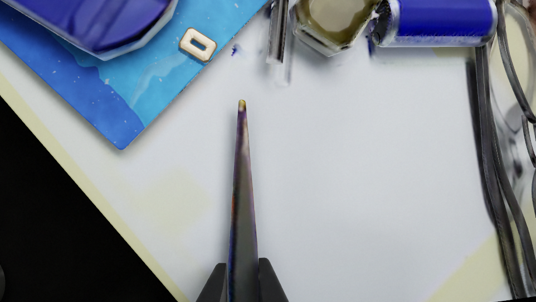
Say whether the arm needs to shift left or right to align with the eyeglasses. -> Relative to my fingers, the eyeglasses are on my right.
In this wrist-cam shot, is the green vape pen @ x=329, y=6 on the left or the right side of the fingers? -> Measured against the claw, the green vape pen lies right.
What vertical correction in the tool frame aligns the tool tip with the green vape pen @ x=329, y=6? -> The gripper's vertical error to the green vape pen @ x=329, y=6, expressed in its own frame, is 8.4 centimetres up.
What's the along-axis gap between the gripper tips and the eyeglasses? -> Along the tool axis, the eyeglasses sit beyond the tool tip by 5.0 centimetres.
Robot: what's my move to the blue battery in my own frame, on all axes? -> To land the fingertips on the blue battery, translate the gripper 6.0 centimetres to the right, 7.6 centimetres up and 4.2 centimetres forward.
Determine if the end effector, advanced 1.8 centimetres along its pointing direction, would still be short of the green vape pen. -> yes
